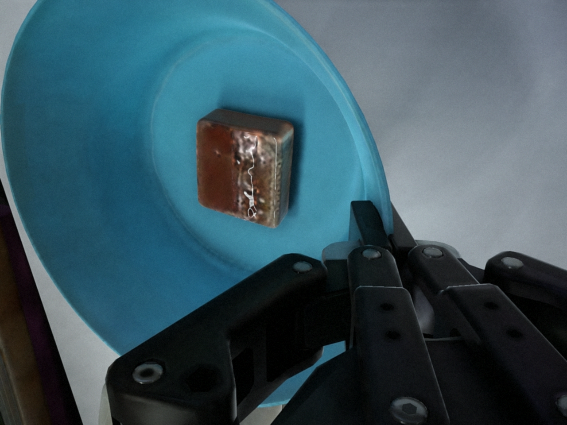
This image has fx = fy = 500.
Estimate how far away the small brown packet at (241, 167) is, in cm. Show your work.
True span ≈ 4.8 cm
Opposite edges: (238, 217), (246, 113)
Span in pixels = √((246 - 238)² + (217 - 113)²) = 104 px
Depth = focal length · true span / span in pixels = 500 · 4.8 / 104 = 23.1 cm
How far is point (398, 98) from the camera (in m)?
0.240
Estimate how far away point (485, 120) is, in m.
0.228
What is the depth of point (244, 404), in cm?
11.0
